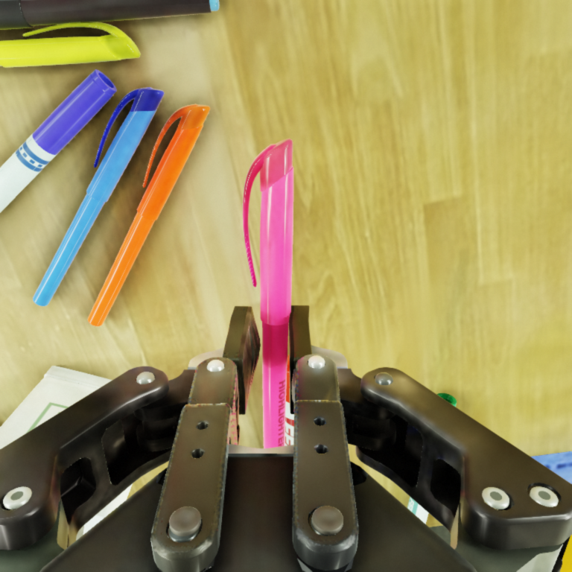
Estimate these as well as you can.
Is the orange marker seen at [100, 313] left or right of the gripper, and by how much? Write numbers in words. one hundred one millimetres left
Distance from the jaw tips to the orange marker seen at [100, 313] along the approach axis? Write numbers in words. eighty-one millimetres
